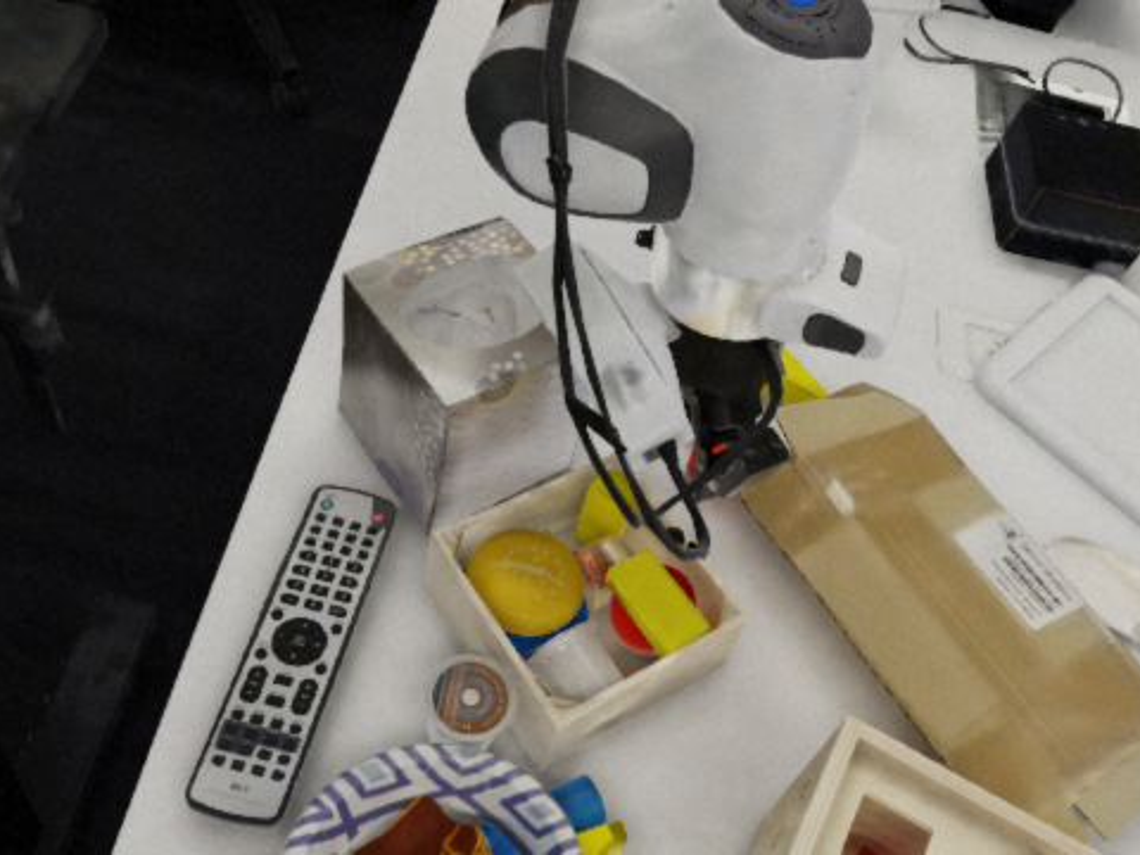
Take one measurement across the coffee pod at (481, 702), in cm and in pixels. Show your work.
Physical size ≈ 4.7 cm
Edge pixels: (425, 694), (514, 707)
Size in pixels = √((514 - 425)² + (707 - 694)²) = 90 px
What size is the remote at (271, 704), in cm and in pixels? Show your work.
Physical size ≈ 20.5 cm
Edge pixels: (227, 824), (353, 489)
Size in pixels = √((353 - 227)² + (824 - 489)²) = 358 px
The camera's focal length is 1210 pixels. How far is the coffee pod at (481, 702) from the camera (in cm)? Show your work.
Depth = focal length · physical size / size in pixels = 1210 · 4.7 / 90 = 63.2 cm
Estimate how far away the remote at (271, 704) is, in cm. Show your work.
Depth = focal length · physical size / size in pixels = 1210 · 20.5 / 358 = 69.3 cm
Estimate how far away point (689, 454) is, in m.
0.823
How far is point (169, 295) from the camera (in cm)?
177.9
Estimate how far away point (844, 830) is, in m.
0.542
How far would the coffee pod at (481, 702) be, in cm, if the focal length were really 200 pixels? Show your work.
Depth = focal length · physical size / size in pixels = 200 · 4.7 / 90 = 10.4 cm
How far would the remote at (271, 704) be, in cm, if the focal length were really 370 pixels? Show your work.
Depth = focal length · physical size / size in pixels = 370 · 20.5 / 358 = 21.2 cm
